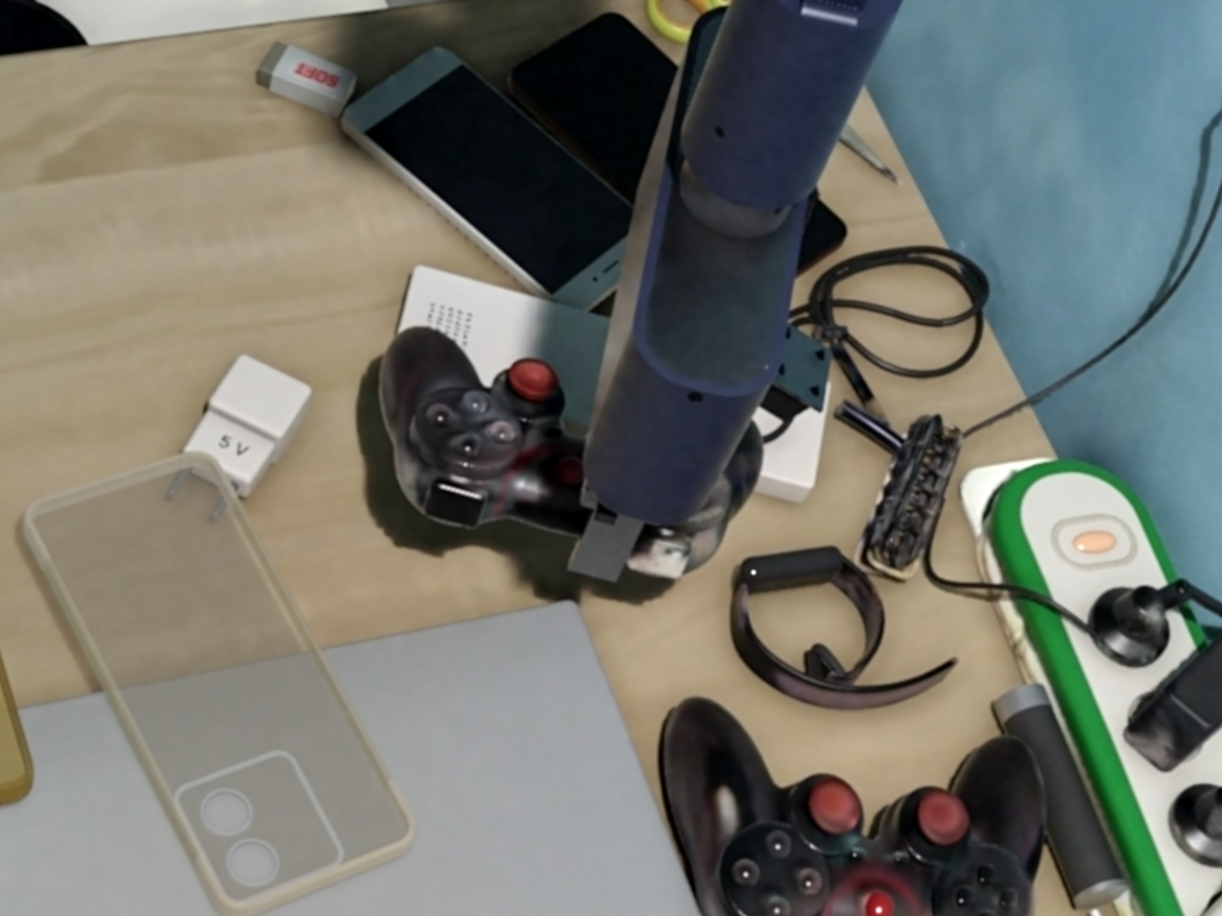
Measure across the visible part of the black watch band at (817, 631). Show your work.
True size ~ 8.6 cm
Endpoints: (742, 561), (895, 702)
Size in pixels = sqrt((895 - 742)**2 + (702 - 561)**2) = 208 px
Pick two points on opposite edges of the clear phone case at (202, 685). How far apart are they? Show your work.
True size ~ 8.4 cm
Endpoints: (122, 726), (311, 630)
Size in pixels = sqrt((311 - 122)**2 + (726 - 630)**2) = 212 px
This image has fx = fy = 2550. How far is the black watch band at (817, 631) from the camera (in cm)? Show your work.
Depth = focal length * true size / size in pixels = 2550 * 8.6 / 208 = 105.4 cm
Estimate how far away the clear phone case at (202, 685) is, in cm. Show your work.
Depth = focal length * true size / size in pixels = 2550 * 8.4 / 212 = 101.0 cm
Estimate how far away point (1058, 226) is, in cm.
113.0
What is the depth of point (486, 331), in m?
1.08
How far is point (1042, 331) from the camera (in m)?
1.16
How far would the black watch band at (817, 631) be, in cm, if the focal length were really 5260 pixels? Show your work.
Depth = focal length * true size / size in pixels = 5260 * 8.6 / 208 = 217.5 cm
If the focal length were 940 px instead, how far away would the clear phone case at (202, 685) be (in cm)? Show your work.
Depth = focal length * true size / size in pixels = 940 * 8.4 / 212 = 37.2 cm
